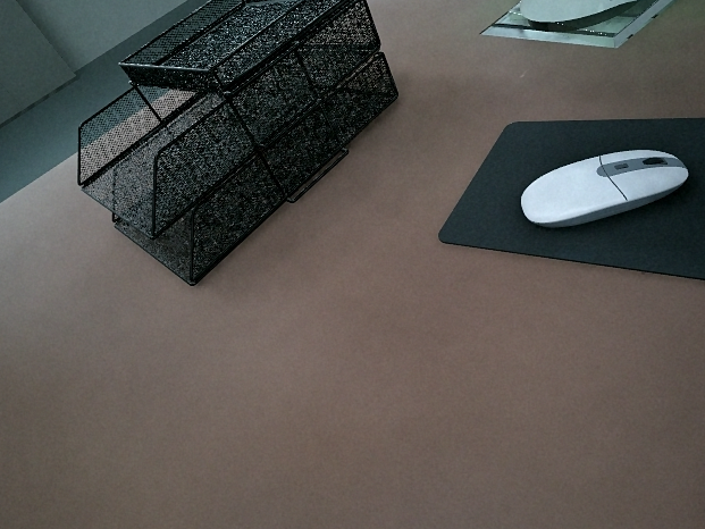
Input: Tell me how far into the scene the black wire mesh organizer located at (237, 84) sits, measured from the camera. Use a full sentence.
Output: The black wire mesh organizer located at (237, 84) is at a depth of 19.2 inches.
Input: How far does the white computer mouse located at (594, 187) lie from the point of view of this shot? Use a full sentence.
Output: In camera coordinates, the white computer mouse located at (594, 187) has a depth of 14.7 inches.
Input: Find the depth of the spot at pixel (573, 209). Use a full sentence.
Output: The camera is separated from the spot at pixel (573, 209) by 14.7 inches.
Input: In terms of distance to the camera, which is greater: the spot at pixel (547, 59) or the spot at pixel (455, 195)? Use a full sentence.
Output: Between the spot at pixel (547, 59) and the spot at pixel (455, 195), the object deeper in the scene is the spot at pixel (547, 59).
Input: Please compute the straight-line distance between the black wire mesh organizer located at (237, 84) and the white computer mouse located at (594, 187). Use a full sentence.
Output: The direct distance between the black wire mesh organizer located at (237, 84) and the white computer mouse located at (594, 187) works out to 12.7 inches.
Input: Let me know the depth of the spot at pixel (593, 465). Use a full sentence.
Output: The spot at pixel (593, 465) is at a depth of 10.7 inches.
Input: From the camera's point of view, is the spot at pixel (450, 67) or the spot at pixel (673, 342) farther away? Use a full sentence.
Output: Of the spot at pixel (673, 342) and the spot at pixel (450, 67), the one with the larger depth is the spot at pixel (450, 67).
